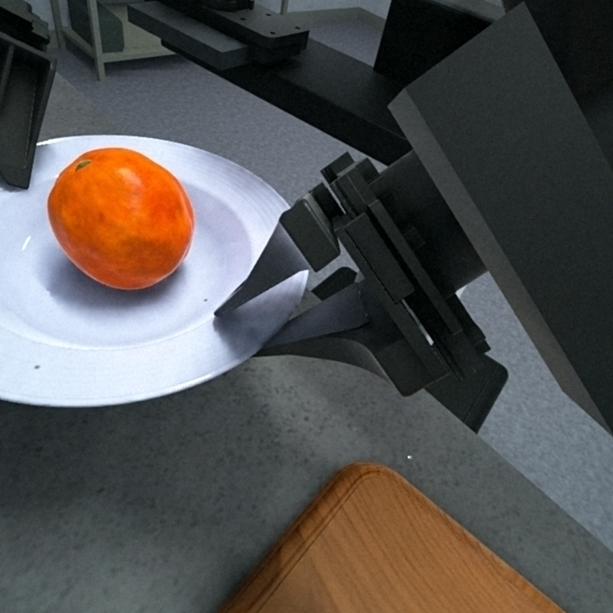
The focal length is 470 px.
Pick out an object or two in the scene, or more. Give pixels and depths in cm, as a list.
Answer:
- orange [102,202]: 23.5 cm

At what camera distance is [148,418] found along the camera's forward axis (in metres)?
0.328

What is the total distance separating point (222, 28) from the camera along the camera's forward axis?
48.5cm

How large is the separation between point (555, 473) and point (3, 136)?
4.702 ft

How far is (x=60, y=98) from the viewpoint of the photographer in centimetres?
60.3

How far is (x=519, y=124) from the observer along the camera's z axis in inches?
3.52

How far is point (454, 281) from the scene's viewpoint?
0.576 ft

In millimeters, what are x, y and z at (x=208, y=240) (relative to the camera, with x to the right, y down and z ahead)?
(-67, -46, 324)

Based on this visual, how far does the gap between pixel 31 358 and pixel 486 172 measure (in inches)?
8.14

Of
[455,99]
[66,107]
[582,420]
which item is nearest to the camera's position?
[455,99]

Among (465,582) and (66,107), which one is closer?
(465,582)

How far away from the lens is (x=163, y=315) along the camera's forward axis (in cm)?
28.0

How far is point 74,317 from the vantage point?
26.7 centimetres

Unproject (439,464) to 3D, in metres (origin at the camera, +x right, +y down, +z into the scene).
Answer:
(0.096, 0.114, 0.344)

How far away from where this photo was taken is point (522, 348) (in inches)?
62.87

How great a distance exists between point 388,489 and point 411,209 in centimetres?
20.7

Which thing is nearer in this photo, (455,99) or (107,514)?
(455,99)

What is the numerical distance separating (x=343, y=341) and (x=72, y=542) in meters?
0.206
